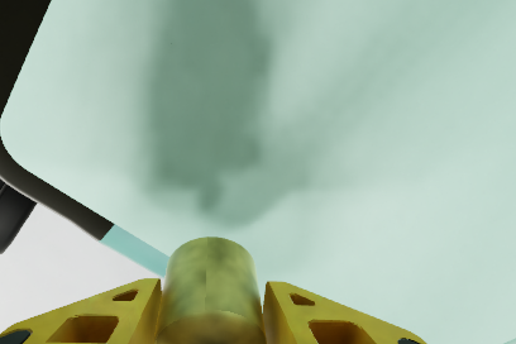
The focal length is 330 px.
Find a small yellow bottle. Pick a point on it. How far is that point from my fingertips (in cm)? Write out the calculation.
Where the fingertips would meet: at (211, 292), depth ~ 9.5 cm
Small yellow bottle: at (220, 318), depth ~ 7.9 cm
Ahead = object depth - fingertip depth = 7.9 - 9.5 = -1.6 cm
Right of the fingertips ~ 0.2 cm
Down from the fingertips ~ 0.1 cm
Distance = sqrt(ahead**2 + right**2 + down**2) = sqrt((-1.6)**2 + 0.2**2 + 0.1**2) = 1.6 cm
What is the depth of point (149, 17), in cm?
9.3
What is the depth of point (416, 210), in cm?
13.3
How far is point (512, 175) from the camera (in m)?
0.124
